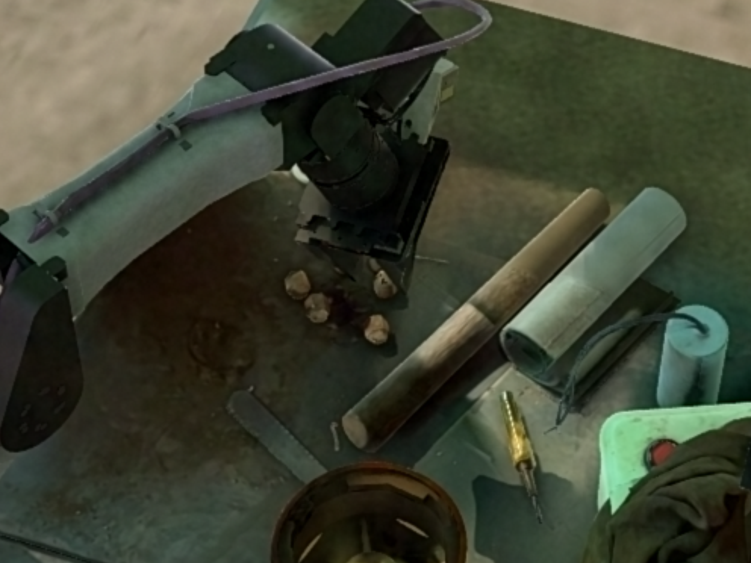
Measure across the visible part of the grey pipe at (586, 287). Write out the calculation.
Physical span ≈ 19.3 cm
Edge pixels: (513, 361), (675, 199)
Span in the image = √((675 − 513)² + (361 − 199)²) = 229 px
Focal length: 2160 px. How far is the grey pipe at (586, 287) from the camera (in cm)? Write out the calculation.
Distance = focal length × physical span ÷ span in the image = 2160 × 19.3 ÷ 229 = 182.0 cm
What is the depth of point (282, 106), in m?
1.349
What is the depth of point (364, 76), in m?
1.429
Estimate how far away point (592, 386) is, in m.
1.725
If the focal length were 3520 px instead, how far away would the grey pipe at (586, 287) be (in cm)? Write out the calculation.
Distance = focal length × physical span ÷ span in the image = 3520 × 19.3 ÷ 229 = 296.7 cm
